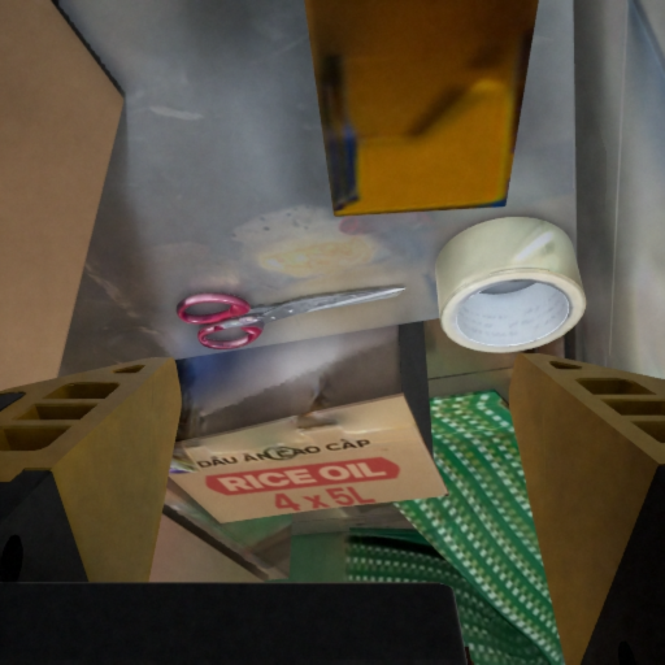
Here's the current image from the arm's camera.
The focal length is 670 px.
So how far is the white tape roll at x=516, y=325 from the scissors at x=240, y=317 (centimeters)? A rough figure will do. Roughly 22 cm.
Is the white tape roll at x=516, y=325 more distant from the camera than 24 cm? Yes
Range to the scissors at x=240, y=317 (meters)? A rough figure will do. It's 0.55 m away.
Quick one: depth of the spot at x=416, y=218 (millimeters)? That's 452 mm.
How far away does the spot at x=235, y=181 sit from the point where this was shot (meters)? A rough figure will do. The camera is 0.43 m from the spot at x=235, y=181.
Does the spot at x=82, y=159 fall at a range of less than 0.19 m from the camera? No
